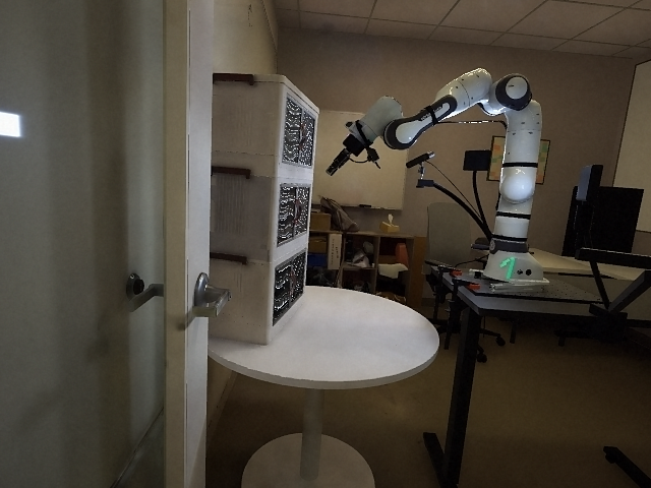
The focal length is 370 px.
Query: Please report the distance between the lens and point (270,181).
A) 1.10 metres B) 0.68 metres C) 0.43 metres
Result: A) 1.10 metres
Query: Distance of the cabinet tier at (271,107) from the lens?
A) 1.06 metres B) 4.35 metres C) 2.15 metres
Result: A) 1.06 metres
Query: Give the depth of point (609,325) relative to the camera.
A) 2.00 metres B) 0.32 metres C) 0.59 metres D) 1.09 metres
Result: D) 1.09 metres
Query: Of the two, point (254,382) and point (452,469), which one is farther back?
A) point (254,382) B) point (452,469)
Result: A) point (254,382)
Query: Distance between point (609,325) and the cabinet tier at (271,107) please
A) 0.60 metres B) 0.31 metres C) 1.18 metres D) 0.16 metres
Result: C) 1.18 metres
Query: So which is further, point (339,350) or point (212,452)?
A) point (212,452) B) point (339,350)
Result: A) point (212,452)
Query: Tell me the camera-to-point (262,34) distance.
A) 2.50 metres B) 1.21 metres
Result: A) 2.50 metres
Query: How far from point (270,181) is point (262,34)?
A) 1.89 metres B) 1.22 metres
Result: A) 1.89 metres
